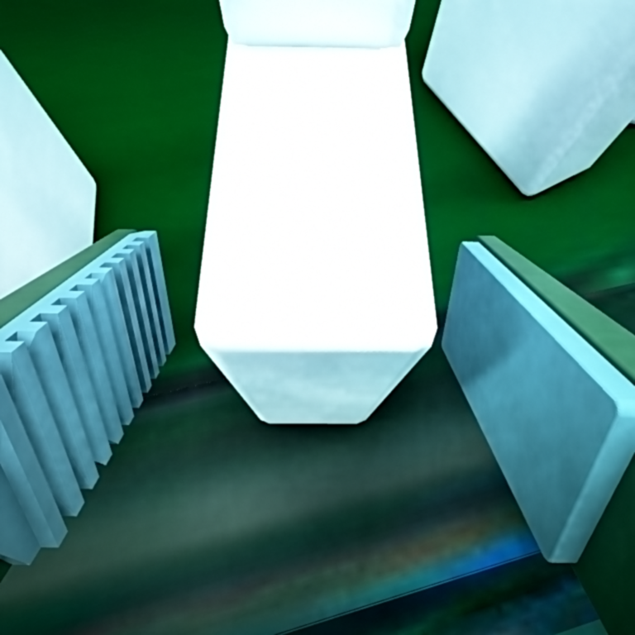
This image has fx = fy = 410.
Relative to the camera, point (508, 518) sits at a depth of 9 centimetres.
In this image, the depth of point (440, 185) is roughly 13 centimetres.
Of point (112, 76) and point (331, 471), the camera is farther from point (112, 76).
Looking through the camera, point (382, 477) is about 9 centimetres away.
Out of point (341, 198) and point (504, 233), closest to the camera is point (341, 198).
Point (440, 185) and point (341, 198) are 9 centimetres apart.
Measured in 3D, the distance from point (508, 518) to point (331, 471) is 4 centimetres.
